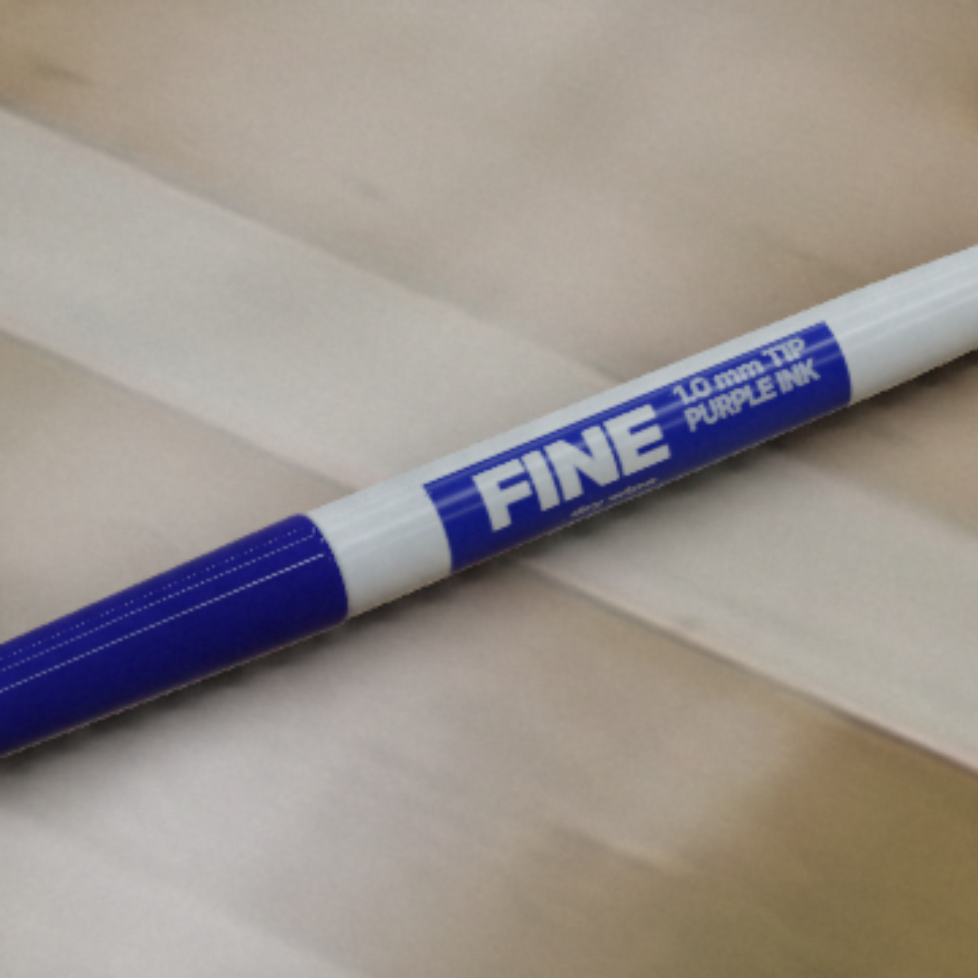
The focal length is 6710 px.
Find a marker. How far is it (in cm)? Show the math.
Position in the image: (585, 446)
Endpoints: (682, 358), (724, 459)
Size in the image = sqrt((724 - 682)**2 + (459 - 358)**2) = 109 px
True size ~ 1.1 cm
Depth = focal length * true size / size in the image = 6710 * 1.1 / 109 = 67.7 cm
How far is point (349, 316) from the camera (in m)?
0.713
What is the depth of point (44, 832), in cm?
67.0
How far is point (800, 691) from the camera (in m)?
0.686
